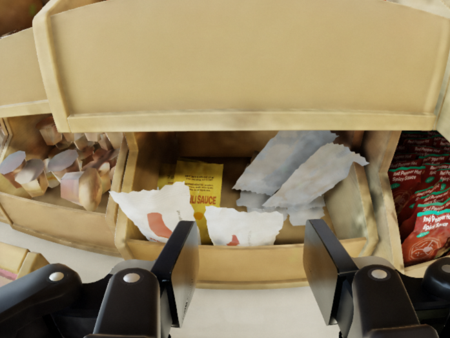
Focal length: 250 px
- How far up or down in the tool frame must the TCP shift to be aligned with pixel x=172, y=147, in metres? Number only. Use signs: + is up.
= 0.019
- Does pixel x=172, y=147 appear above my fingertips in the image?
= yes
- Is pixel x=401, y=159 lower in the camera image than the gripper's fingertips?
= no
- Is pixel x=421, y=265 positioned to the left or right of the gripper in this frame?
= right
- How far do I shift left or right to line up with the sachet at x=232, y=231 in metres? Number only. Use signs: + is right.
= -0.010
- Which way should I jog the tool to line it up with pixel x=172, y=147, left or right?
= left
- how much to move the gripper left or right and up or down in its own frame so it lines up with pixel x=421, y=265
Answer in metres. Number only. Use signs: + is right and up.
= [0.106, -0.039]
